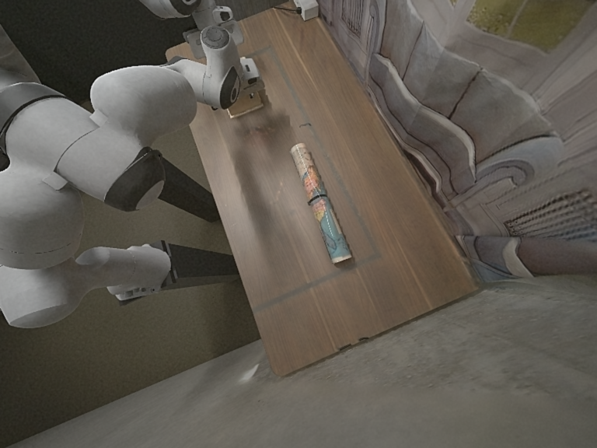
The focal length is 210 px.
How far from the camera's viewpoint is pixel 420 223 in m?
0.765

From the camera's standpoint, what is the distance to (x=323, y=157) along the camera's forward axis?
84.7 cm

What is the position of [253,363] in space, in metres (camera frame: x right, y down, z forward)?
(-0.215, 0.659, 1.012)

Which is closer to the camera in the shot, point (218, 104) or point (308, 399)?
point (308, 399)

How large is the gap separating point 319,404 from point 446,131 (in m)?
0.783

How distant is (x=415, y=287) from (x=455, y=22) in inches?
27.07

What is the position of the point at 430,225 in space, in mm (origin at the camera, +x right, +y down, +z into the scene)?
(468, 4, 761)

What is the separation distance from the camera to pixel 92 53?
5.851 ft

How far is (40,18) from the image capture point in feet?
4.938

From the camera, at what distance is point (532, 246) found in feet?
1.534

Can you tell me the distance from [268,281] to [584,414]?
67.5cm

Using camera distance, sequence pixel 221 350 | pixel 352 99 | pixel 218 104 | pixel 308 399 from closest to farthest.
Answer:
pixel 308 399
pixel 218 104
pixel 352 99
pixel 221 350

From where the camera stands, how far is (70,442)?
3.214 ft

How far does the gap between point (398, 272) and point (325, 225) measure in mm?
299

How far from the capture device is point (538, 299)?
0.538 metres

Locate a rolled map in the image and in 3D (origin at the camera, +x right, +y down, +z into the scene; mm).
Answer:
[340, 245], at (138, 71, 709)

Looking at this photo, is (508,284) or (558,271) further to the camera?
(508,284)

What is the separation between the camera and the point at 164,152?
6.294 feet
